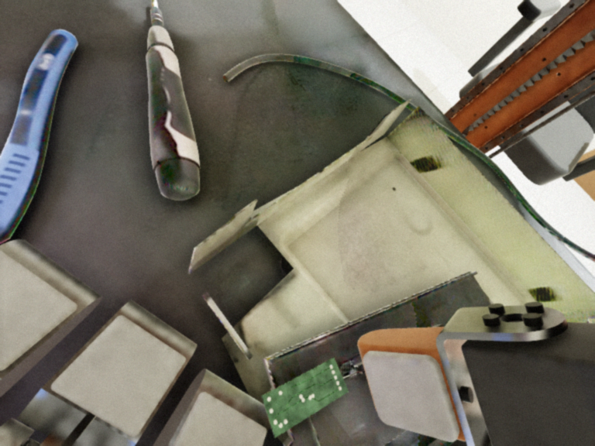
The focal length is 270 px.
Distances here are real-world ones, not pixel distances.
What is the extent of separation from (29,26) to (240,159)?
0.441 feet

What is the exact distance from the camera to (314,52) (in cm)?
22.8

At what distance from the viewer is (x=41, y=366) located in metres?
0.102

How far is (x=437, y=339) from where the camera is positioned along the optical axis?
0.249 ft

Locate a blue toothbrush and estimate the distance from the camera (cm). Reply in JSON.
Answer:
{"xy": [42, 93], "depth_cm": 12.9}

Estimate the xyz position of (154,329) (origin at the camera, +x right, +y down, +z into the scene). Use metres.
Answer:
(-0.048, 0.036, 0.093)

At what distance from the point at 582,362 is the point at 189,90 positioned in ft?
0.666

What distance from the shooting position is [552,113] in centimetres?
95.6

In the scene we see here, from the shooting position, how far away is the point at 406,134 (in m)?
0.191

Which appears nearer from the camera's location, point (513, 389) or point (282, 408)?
point (513, 389)

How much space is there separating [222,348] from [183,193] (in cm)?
7.4

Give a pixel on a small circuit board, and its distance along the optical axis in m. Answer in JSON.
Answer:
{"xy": [326, 379], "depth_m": 0.106}

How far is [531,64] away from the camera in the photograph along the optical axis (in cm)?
55.2

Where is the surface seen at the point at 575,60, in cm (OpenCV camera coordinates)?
(51.5, -30.1, 50.6)

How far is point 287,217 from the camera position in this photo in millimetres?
148

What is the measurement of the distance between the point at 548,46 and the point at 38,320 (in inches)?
31.38

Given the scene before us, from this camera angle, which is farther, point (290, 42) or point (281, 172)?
point (290, 42)

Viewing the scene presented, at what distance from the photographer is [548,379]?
59 millimetres

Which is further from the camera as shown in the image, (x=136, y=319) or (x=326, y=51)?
(x=326, y=51)
